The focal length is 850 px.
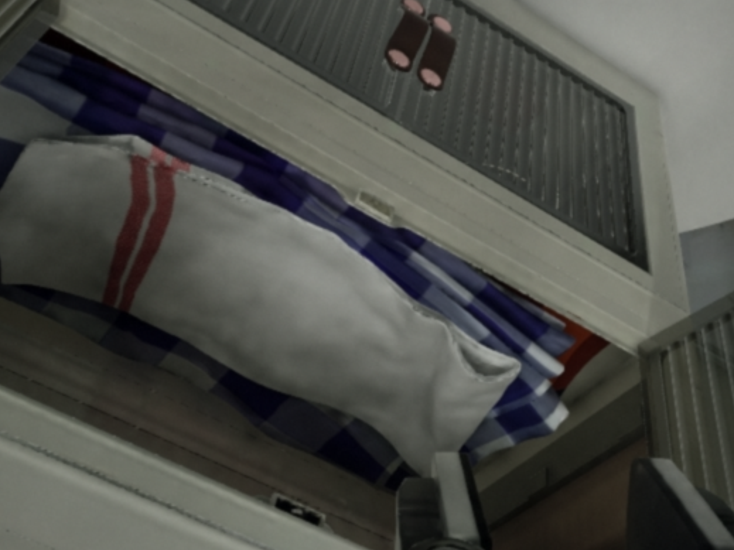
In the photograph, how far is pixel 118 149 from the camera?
0.445 metres

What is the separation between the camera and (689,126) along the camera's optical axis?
0.756 meters

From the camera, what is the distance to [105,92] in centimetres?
44.9

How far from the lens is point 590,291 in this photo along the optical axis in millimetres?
504

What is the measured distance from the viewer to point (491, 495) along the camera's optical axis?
656 millimetres

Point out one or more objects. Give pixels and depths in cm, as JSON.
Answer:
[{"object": "white towel", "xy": [140, 208], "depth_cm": 50.9}]

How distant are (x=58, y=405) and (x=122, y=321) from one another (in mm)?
83

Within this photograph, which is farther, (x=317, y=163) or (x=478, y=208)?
(x=478, y=208)

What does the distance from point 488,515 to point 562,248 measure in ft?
0.786

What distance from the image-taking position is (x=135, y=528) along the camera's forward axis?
0.281 metres

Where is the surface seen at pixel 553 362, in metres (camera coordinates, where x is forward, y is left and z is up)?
(0.495, -0.109, -0.051)

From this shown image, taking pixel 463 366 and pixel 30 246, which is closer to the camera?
pixel 463 366

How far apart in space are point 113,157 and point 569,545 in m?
0.373

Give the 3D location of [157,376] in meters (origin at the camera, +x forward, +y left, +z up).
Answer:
(0.659, 0.163, -0.079)

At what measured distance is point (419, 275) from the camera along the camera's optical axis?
0.483 metres

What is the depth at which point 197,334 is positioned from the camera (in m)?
0.582

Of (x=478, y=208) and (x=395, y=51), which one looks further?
(x=395, y=51)

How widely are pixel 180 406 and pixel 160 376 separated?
2.8 cm
